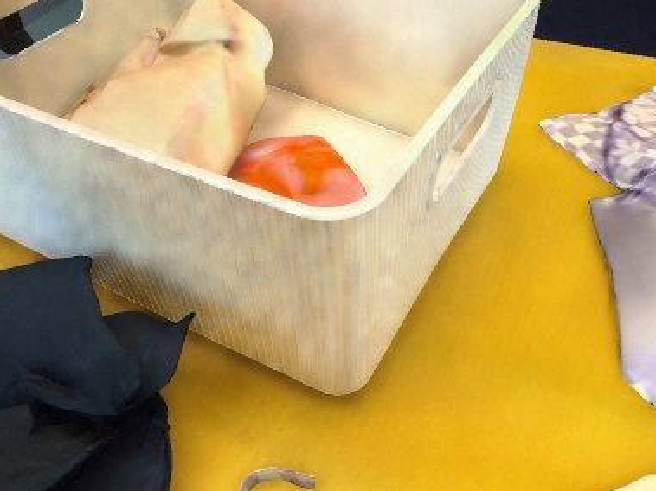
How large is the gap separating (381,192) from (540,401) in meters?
0.192

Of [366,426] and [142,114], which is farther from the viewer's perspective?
[142,114]

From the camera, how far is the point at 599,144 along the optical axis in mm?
535

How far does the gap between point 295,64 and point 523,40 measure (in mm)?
237

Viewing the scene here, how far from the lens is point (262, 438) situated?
367mm

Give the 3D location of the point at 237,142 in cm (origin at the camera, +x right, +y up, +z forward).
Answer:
(-6.9, 7.9, 47.9)

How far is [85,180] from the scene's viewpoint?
1.115 feet

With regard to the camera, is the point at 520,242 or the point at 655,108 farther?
the point at 655,108

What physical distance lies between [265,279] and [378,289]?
5.8 centimetres

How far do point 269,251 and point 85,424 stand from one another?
172 millimetres

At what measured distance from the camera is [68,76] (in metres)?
0.553

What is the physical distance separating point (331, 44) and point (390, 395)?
318mm

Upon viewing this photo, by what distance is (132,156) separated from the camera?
0.991 ft

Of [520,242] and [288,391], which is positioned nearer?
[288,391]

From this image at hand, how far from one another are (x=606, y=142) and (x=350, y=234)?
356mm

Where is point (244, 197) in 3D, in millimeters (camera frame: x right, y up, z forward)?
(-37, 21, 278)

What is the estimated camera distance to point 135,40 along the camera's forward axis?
60.7 centimetres

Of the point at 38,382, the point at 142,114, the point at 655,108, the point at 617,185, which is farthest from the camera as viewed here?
the point at 655,108

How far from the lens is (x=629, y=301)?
0.415 meters

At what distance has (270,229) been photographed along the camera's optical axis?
0.285 metres

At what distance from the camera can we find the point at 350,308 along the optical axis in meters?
0.310

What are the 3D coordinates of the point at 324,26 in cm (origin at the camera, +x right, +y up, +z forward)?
(-0.3, 19.0, 54.2)

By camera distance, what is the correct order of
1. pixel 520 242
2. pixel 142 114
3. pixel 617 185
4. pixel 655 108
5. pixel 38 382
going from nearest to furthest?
pixel 38 382
pixel 142 114
pixel 520 242
pixel 617 185
pixel 655 108
